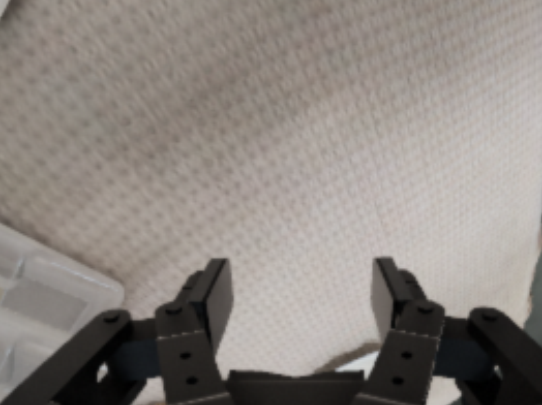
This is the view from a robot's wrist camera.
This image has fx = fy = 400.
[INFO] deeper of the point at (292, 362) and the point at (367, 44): point at (292, 362)
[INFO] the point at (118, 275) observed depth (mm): 235
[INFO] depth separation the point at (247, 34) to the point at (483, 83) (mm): 70
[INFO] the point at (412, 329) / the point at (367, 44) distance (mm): 172
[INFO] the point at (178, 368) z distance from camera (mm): 76
